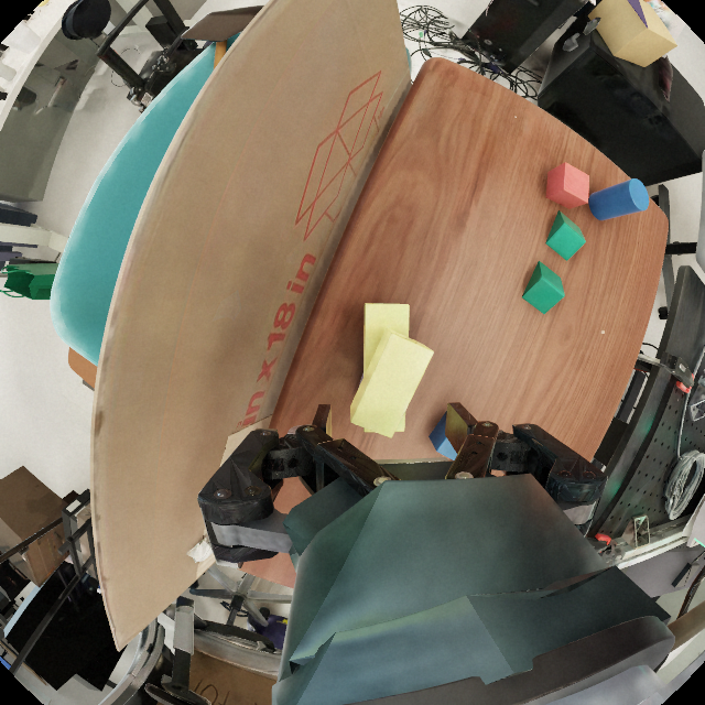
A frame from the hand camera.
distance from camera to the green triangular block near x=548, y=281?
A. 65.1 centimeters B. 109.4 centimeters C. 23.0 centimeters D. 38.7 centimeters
C
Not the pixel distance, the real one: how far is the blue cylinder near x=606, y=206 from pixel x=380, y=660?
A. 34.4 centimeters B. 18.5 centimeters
A
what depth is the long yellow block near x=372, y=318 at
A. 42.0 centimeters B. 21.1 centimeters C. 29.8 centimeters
B
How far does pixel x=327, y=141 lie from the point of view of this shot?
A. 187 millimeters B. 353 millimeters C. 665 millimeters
A
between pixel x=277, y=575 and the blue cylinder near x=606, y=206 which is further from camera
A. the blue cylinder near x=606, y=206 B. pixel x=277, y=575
B
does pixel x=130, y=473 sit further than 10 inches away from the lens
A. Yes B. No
B
